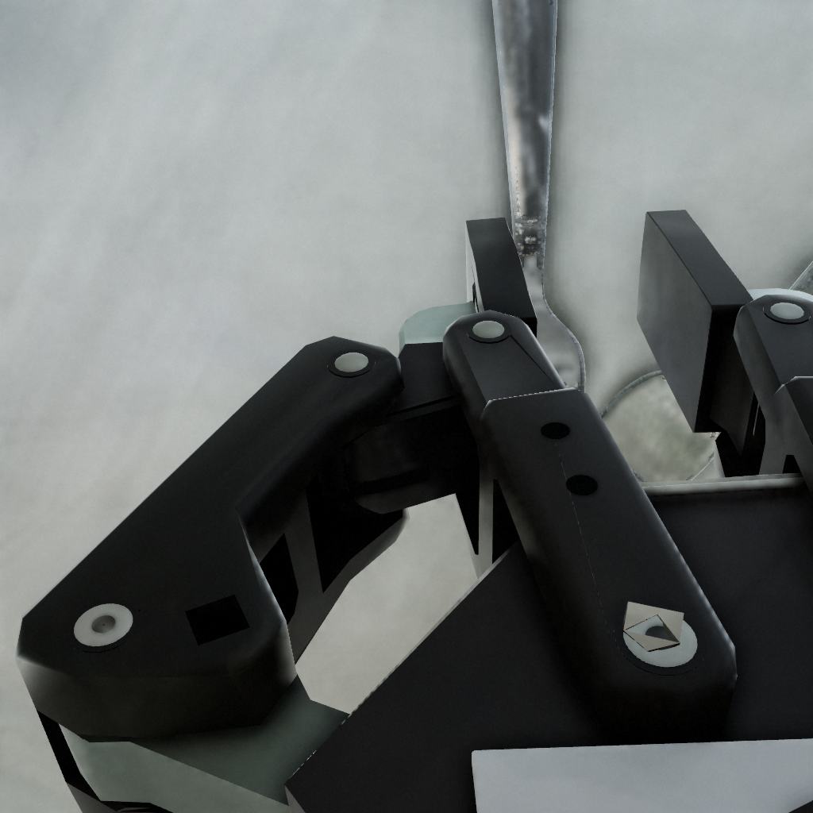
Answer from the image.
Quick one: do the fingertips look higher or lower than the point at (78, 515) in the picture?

Higher

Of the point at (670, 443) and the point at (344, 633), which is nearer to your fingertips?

The point at (670, 443)

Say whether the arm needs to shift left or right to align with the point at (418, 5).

Left

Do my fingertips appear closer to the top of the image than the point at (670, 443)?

Yes

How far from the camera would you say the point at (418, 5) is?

20.3 cm

